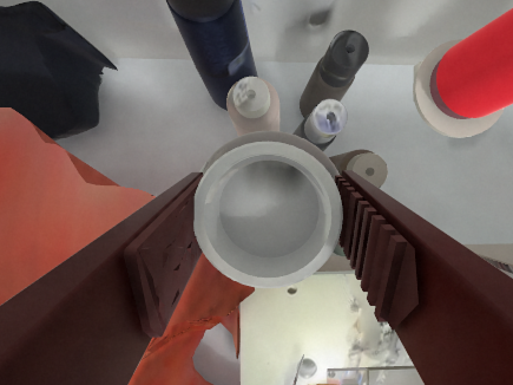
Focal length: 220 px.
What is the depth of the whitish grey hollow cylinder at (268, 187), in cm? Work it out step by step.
Physical size ~ 5.5 cm
Edge pixels: (268, 131), (268, 287)
Size in the image = 287 - 131 = 156 px
Distance from the camera = focal length * physical size / size in the image = 220 * 5.5 / 156 = 7.8 cm
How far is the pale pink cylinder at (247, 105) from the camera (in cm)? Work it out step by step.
Physical size ~ 4.4 cm
Edge pixels: (227, 109), (279, 101)
Size in the image = sqrt((279 - 227)**2 + (109 - 101)**2) = 53 px
Distance from the camera = focal length * physical size / size in the image = 220 * 4.4 / 53 = 18.3 cm
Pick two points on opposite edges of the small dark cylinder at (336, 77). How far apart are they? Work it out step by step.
Physical size ~ 3.7 cm
Edge pixels: (316, 65), (350, 86)
Size in the image = sqrt((350 - 316)**2 + (86 - 65)**2) = 40 px
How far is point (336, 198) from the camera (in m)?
0.061
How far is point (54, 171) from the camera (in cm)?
14.1
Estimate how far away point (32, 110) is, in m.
0.224
